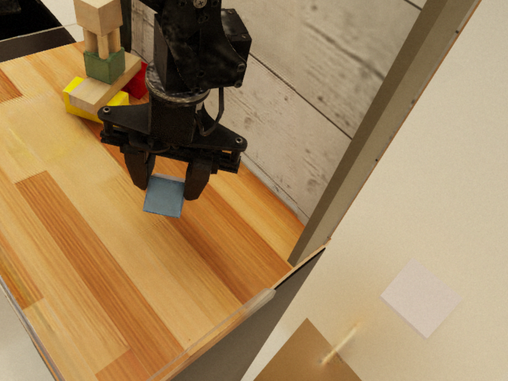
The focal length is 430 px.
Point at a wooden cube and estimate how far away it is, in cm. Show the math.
Location: (97, 16)
Edges: (76, 15), (120, 8)
Size in pixels = √((120 - 76)² + (15 - 8)²) = 45 px
Actual size ≈ 4.0 cm
Distance = focal length × actual size / size in pixels = 430 × 4.0 / 45 = 38.2 cm
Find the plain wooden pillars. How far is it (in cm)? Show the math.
Location: (90, 37)
Edges: (84, 43), (120, 43)
Size in pixels = 120 - 84 = 36 px
Actual size ≈ 3.2 cm
Distance = focal length × actual size / size in pixels = 430 × 3.2 / 36 = 38.2 cm
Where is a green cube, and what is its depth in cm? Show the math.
Location: (100, 66)
Edges: (85, 68), (124, 64)
Size in pixels = √((124 - 85)² + (68 - 64)²) = 39 px
Actual size ≈ 3.9 cm
Distance = focal length × actual size / size in pixels = 430 × 3.9 / 39 = 43.0 cm
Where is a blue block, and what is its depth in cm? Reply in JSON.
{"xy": [166, 195], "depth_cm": 33.6}
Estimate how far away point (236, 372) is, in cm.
62.5
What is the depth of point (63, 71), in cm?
50.4
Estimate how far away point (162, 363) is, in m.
0.32
